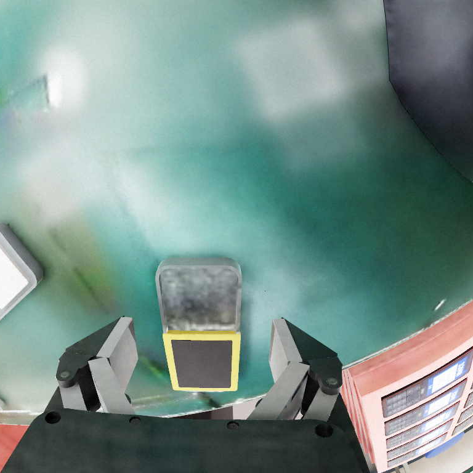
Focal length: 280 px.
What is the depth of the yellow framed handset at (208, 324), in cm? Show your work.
Real size: about 4.8 cm
Endpoints: (161, 324), (240, 324)
Apparent size = 240 - 161 = 79 px
Depth = focal length * real size / apparent size = 280 * 4.8 / 79 = 17.0 cm
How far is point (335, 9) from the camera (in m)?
0.103
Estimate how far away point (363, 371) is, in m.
0.262
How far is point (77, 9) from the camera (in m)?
0.102
